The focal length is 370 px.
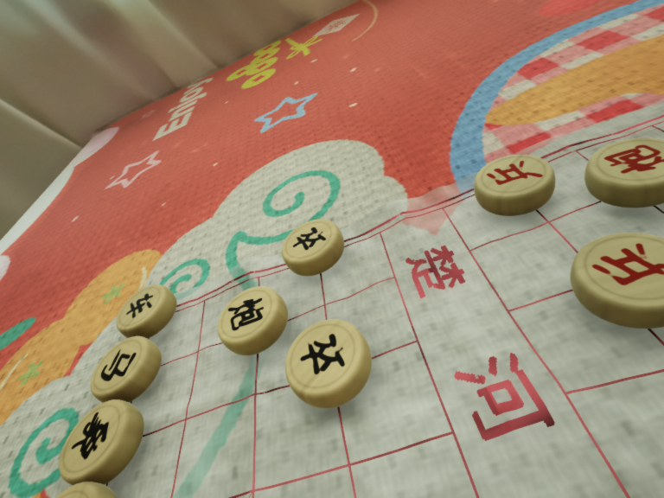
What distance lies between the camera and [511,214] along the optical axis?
0.139m

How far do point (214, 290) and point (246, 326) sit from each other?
0.163ft

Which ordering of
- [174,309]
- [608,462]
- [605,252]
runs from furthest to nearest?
[174,309]
[605,252]
[608,462]

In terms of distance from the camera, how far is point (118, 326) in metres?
0.172

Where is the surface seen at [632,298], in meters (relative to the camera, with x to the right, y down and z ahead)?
(0.076, 0.013, 0.093)

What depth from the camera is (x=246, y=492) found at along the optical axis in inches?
4.24

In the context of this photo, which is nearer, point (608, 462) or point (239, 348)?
point (608, 462)

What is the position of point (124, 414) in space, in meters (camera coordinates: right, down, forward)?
(-0.075, 0.060, 0.132)

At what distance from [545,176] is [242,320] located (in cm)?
12.5

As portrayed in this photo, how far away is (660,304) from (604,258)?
0.018 meters

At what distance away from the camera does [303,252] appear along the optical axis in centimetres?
15.8

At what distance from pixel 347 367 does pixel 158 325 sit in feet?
0.345

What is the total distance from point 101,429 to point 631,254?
0.588ft

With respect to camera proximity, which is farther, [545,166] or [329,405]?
[545,166]

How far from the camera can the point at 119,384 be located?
0.473 ft

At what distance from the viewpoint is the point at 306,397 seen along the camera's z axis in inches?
4.35

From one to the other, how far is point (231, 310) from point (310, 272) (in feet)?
0.118

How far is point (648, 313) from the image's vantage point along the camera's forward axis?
3.59 inches

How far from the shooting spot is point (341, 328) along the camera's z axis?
122 millimetres

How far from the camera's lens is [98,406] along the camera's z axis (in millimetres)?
140

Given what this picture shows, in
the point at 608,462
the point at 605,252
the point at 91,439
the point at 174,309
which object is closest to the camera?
the point at 608,462

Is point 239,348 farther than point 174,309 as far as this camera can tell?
No

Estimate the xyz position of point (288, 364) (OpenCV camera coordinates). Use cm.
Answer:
(-1.4, 3.8, 12.0)
